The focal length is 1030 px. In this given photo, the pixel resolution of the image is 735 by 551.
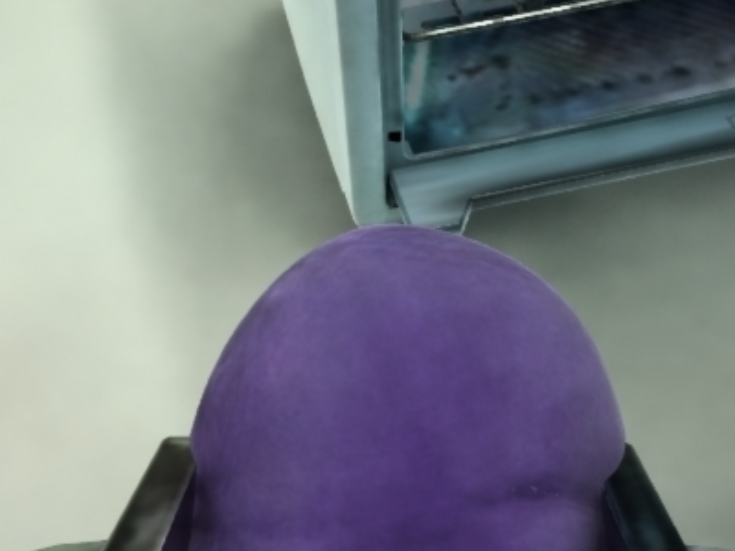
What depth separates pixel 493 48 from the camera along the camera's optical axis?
0.357m

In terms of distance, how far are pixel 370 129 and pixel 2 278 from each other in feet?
0.503

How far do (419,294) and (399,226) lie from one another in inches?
0.76

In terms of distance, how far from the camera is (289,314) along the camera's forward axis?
14.0 cm

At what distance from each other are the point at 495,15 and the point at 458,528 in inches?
10.93

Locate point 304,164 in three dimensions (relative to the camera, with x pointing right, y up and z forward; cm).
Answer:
(-2.4, 4.3, 39.4)

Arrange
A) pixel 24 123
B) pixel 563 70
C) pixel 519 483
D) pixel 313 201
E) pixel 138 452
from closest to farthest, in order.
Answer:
1. pixel 519 483
2. pixel 138 452
3. pixel 563 70
4. pixel 313 201
5. pixel 24 123

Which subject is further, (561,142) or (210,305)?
(210,305)

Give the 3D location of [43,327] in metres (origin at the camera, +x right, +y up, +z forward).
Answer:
(-0.110, -0.018, 0.352)

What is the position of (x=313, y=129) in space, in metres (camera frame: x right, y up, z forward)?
(-0.021, 0.058, 0.406)

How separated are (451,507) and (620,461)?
1.21 inches

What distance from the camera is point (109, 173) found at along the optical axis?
0.397 metres

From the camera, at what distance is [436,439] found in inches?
4.89

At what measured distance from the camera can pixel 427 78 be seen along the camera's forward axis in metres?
0.349

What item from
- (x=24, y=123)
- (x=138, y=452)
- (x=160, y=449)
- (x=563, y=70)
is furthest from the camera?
(x=24, y=123)

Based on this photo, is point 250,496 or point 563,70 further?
point 563,70

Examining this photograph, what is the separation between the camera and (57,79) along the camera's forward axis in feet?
1.421

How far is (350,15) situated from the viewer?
0.866ft

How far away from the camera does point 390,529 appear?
0.400 feet

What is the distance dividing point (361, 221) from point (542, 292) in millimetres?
190

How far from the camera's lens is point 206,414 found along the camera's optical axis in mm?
145

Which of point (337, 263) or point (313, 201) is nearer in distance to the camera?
point (337, 263)

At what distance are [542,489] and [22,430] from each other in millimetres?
239
